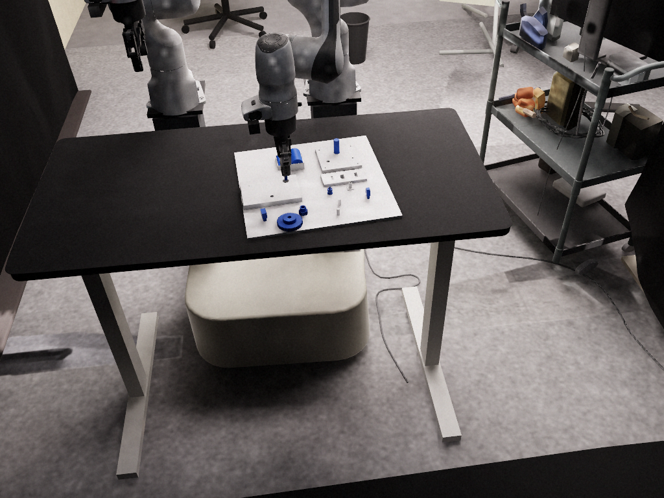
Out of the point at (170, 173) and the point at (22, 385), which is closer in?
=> point at (170, 173)
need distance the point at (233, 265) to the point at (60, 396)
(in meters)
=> 0.76
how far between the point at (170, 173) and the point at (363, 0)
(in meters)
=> 0.74
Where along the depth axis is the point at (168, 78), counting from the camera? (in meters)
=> 1.91
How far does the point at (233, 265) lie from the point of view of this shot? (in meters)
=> 2.31
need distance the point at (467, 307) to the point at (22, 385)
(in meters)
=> 1.69
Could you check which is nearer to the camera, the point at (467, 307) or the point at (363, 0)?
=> point at (363, 0)
